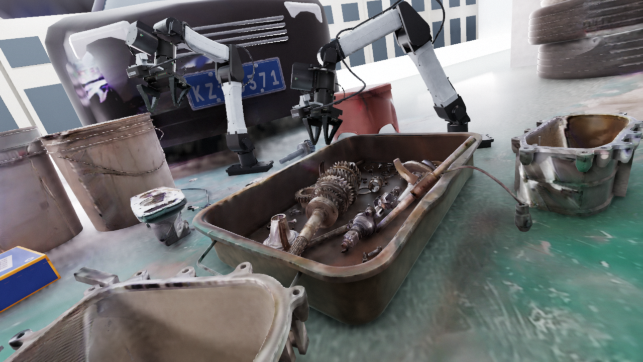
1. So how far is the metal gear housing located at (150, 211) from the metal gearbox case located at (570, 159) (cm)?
85
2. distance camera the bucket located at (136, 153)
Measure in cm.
87
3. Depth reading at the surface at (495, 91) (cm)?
175
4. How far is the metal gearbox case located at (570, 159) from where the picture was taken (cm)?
49
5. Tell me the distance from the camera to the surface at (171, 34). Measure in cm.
85
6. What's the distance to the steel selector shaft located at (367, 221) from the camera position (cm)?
56
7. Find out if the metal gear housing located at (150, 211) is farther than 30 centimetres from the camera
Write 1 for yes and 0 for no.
1
